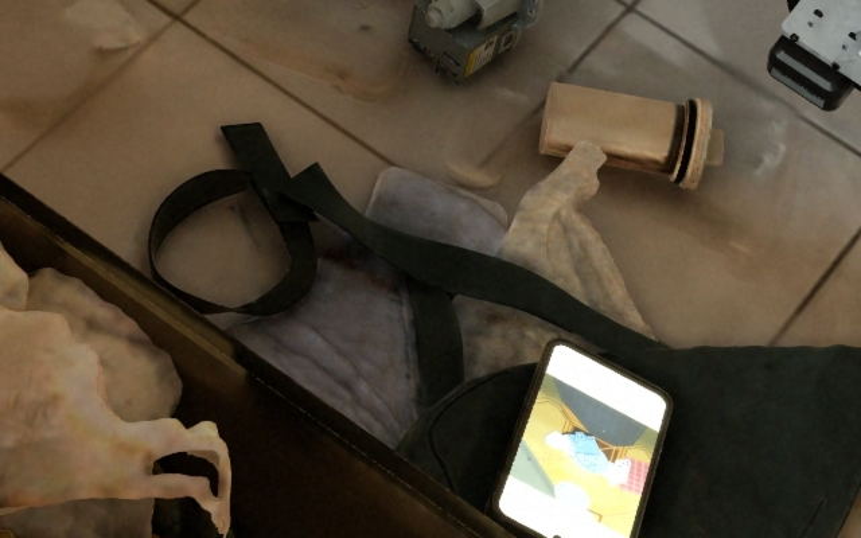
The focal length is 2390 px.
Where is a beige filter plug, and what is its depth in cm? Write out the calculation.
Pixel: (638, 147)
Edge pixels: (542, 118), (723, 148)
Apparent span = sqrt((723 - 542)**2 + (148 - 118)**2) = 183 px
Real span ~ 11.2 cm
Distance = focal length * real span / apparent span = 2390 * 11.2 / 183 = 146.3 cm
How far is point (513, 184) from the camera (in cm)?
141.6
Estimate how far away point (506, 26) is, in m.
1.44
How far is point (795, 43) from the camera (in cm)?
114.3
